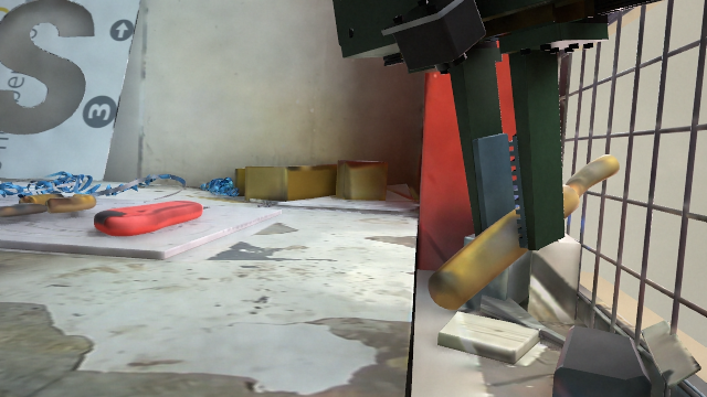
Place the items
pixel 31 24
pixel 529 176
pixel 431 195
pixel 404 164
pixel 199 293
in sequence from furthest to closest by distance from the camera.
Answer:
1. pixel 31 24
2. pixel 404 164
3. pixel 431 195
4. pixel 199 293
5. pixel 529 176

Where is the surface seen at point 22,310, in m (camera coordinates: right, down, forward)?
(-0.161, 0.054, 0.268)

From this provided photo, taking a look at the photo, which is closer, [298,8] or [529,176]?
[529,176]

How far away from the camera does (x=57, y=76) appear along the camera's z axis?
3.744 ft

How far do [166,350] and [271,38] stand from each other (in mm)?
941

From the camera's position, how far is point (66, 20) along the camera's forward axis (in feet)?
3.71

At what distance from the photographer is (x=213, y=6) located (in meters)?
1.09

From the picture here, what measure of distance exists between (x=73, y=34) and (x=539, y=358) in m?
1.11

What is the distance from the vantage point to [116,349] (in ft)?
0.73

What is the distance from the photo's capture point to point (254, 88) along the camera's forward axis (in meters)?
1.09

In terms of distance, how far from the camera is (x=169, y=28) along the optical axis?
3.625 ft

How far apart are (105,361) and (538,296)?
1.364 feet

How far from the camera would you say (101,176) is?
98.2cm

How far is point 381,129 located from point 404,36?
34.41 inches

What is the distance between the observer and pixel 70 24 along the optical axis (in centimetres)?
113.0

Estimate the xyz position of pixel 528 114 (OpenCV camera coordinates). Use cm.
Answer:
(6.8, -3.3, 21.3)

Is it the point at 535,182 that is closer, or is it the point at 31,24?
the point at 535,182
